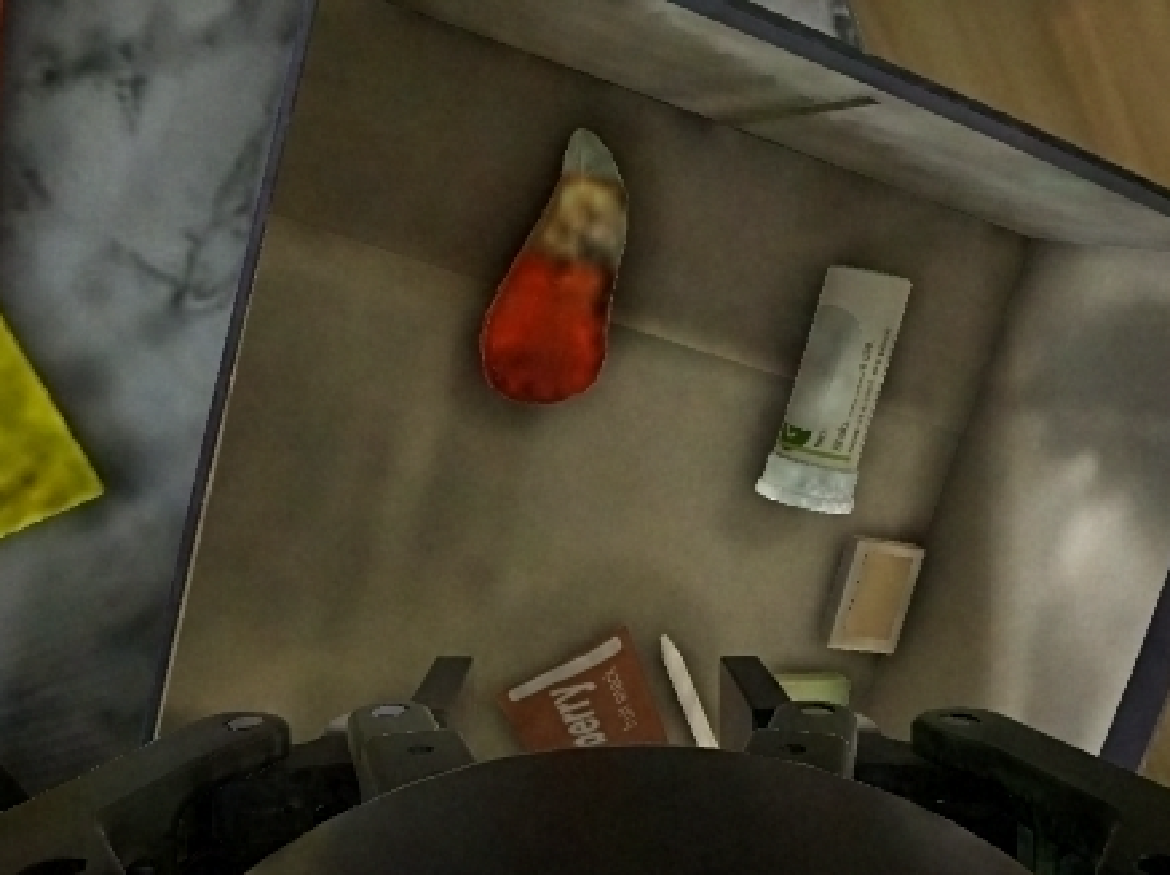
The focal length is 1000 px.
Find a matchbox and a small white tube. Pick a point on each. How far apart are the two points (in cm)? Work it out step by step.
Matchbox: at (884, 603), depth ≈ 38.5 cm
Small white tube: at (825, 413), depth ≈ 33.3 cm
Gap across the image ≈ 7.8 cm
Depth gap = 38.5 - 33.3 = 5.2 cm
Straight-line distance = sqrt(gap across the image^2 + depth gap^2) = sqrt(7.8^2 + 5.2^2) = 9.4 cm
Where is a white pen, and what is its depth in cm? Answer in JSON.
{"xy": [692, 699], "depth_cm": 37.0}
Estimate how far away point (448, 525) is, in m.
0.332
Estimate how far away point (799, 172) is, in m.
0.336
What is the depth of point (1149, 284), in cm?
32.1
